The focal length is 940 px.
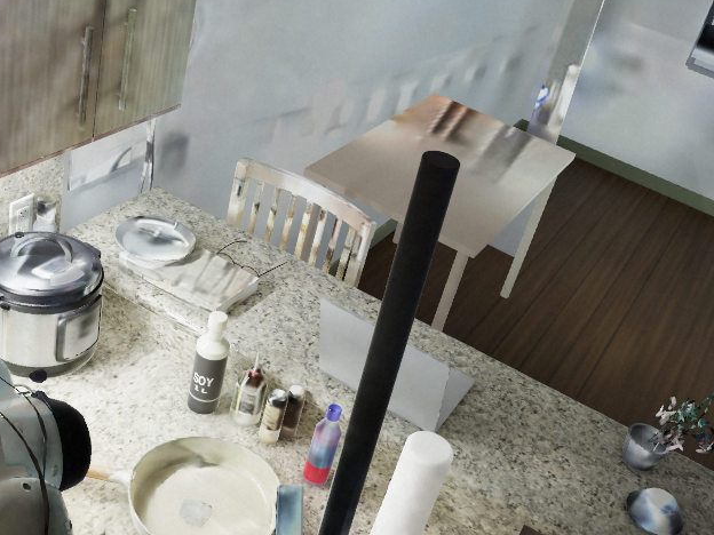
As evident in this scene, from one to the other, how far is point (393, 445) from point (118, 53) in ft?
3.001

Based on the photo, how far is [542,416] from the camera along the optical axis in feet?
6.680

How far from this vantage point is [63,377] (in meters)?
1.955

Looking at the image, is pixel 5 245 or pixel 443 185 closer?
pixel 443 185

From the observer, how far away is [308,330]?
2088 millimetres

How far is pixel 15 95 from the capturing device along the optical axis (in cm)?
139.9

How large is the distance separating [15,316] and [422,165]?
1.271 m

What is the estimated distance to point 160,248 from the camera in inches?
84.27

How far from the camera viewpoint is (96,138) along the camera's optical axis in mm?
1621

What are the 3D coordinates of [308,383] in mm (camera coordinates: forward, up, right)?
(1941, -241, -101)

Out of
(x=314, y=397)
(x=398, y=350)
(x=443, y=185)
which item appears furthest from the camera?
(x=314, y=397)

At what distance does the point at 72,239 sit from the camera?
1990 mm

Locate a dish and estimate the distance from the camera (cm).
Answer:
(151, 234), 217.8 cm

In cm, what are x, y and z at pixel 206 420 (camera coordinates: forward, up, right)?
(195.4, -31.9, -31.5)

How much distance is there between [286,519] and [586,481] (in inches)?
34.70

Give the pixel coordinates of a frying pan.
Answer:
(175,473)

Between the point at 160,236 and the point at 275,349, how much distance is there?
1.366 feet

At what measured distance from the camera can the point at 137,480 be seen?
68.71 inches

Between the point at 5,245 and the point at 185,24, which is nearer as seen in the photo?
the point at 185,24
